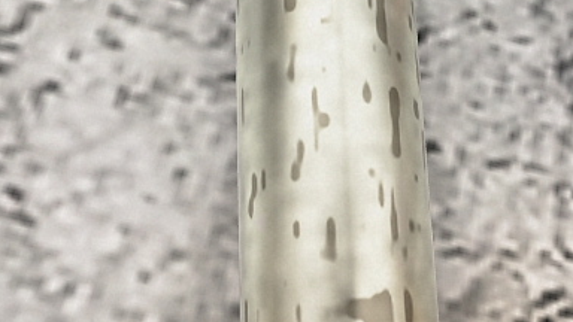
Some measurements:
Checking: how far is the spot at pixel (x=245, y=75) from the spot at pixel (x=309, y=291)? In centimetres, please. 3.8 cm
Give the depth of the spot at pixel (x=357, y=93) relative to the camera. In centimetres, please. 7.4 cm
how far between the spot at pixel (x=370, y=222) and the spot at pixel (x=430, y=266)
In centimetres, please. 1.4 cm
